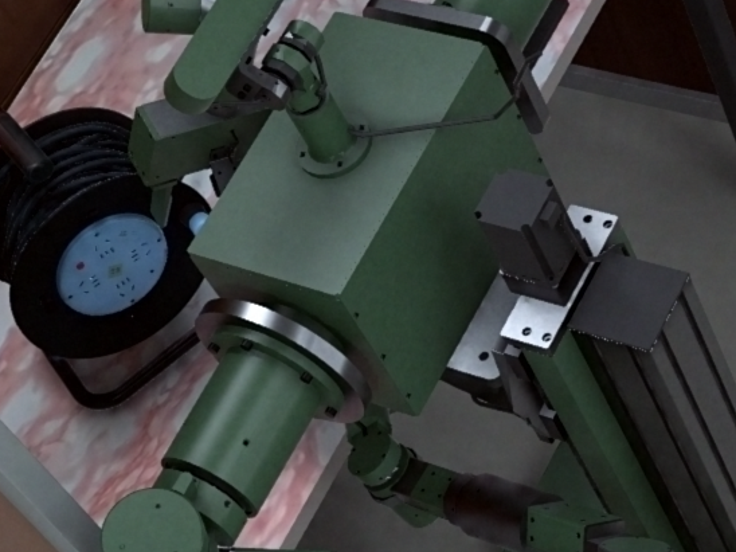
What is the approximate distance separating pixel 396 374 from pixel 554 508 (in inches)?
7.07

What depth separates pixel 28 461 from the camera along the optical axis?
1.886 m

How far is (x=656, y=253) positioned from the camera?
10.829ft

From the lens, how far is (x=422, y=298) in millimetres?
2032

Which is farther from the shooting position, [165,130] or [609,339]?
[165,130]

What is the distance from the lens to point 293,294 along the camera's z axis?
6.455 ft

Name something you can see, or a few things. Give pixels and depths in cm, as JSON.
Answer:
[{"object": "black cable reel", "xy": [81, 198], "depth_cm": 232.4}]

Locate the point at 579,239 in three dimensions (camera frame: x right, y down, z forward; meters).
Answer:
(0.179, -0.031, 1.980)

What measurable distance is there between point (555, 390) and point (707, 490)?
0.209 metres

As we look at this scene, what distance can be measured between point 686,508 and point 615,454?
124 millimetres

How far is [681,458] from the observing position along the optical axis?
6.943 feet

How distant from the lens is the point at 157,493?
1.902 m

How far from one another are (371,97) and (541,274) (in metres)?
0.222

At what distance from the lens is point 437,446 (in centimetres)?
324.7

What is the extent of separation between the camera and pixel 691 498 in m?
2.186

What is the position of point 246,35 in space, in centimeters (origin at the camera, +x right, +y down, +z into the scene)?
(-9.8, -19.5, 190.0)
